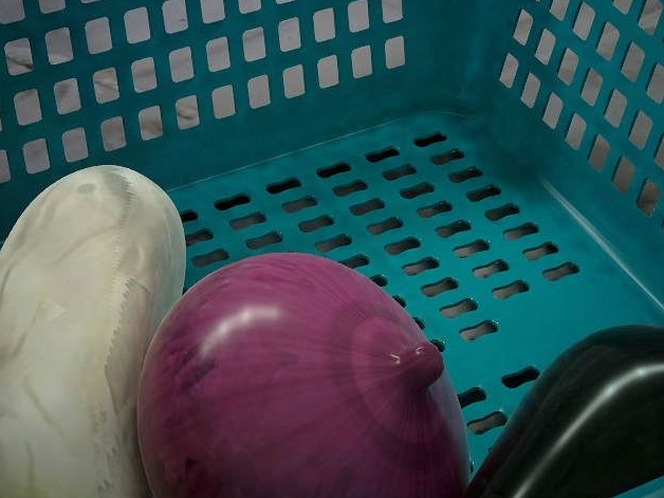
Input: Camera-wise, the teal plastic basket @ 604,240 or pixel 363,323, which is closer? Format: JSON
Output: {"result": "pixel 363,323"}
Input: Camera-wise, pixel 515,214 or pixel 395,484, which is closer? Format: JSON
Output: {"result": "pixel 395,484"}
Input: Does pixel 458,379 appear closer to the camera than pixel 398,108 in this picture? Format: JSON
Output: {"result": true}
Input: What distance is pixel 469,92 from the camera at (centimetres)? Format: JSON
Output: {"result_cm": 49.8}
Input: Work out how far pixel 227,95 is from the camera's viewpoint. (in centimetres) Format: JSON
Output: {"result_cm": 51.2}
